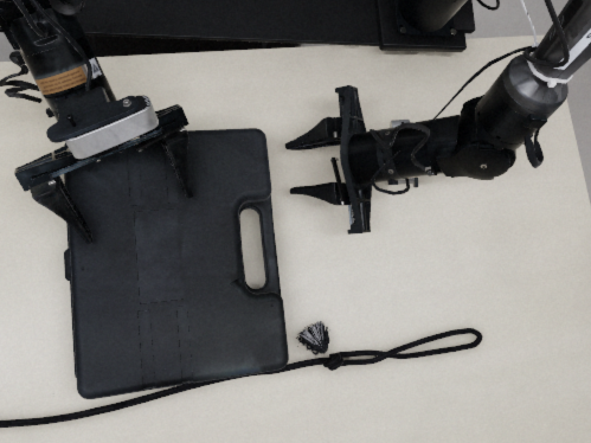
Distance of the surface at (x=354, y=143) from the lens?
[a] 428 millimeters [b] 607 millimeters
b
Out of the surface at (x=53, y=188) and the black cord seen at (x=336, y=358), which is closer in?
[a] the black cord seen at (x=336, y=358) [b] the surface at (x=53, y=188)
b
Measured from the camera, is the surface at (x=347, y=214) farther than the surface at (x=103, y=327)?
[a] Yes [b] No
a
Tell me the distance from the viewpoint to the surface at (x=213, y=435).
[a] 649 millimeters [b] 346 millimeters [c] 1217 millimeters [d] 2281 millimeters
a
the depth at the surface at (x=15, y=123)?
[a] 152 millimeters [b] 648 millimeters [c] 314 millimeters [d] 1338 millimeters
b
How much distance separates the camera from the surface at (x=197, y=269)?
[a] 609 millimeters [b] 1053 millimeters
a
